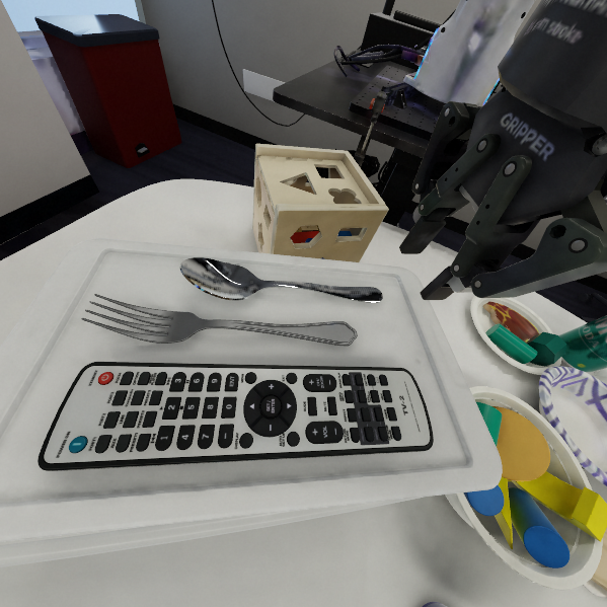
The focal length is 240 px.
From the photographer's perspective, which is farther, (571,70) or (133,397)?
(133,397)

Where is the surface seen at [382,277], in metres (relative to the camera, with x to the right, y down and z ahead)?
(0.085, -0.029, 0.261)

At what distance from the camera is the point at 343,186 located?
0.323 m

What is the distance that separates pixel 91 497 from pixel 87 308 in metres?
0.120

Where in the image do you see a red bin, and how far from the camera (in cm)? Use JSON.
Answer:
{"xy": [107, 82], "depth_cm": 127.4}

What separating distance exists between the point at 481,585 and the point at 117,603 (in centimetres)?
31.0

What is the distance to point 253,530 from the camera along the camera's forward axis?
224 millimetres

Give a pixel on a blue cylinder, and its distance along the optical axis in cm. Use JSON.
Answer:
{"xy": [547, 538], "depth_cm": 21.0}

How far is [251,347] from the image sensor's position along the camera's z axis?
18.7 centimetres

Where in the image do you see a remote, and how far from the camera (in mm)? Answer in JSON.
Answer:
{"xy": [142, 402], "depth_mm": 131}

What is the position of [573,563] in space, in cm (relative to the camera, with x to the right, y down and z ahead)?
(22.5, 21.6, 21.2)

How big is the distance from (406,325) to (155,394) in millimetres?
204

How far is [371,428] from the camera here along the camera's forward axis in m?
0.146

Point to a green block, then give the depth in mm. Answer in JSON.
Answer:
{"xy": [555, 346], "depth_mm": 366}

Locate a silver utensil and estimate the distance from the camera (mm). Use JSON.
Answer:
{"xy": [192, 325], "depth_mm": 177}

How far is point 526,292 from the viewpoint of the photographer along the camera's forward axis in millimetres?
139

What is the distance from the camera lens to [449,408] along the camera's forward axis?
0.190m

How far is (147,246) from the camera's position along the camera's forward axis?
0.215m

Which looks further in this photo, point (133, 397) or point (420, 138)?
point (420, 138)

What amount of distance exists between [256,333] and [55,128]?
1.679 m

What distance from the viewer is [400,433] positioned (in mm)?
148

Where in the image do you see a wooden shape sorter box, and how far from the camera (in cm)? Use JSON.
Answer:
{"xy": [273, 183], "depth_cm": 29.5}

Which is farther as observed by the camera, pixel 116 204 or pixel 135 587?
pixel 116 204
